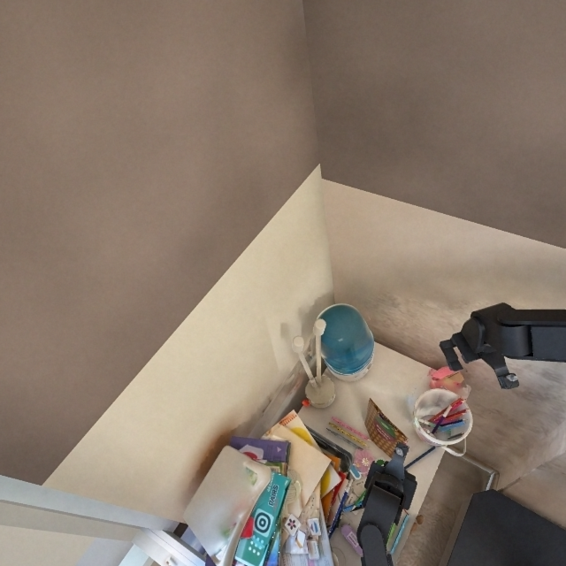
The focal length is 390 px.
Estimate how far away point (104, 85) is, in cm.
47.9
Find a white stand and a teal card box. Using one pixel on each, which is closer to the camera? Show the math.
White stand: at (320, 384), depth ≈ 134.5 cm
Teal card box: at (253, 546), depth ≈ 93.8 cm
Comparison: 93.8 < 134.5
Answer: teal card box
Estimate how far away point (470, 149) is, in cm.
75.0
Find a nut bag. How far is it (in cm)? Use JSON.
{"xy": [387, 434], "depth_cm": 113.4}
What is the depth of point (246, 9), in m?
0.619
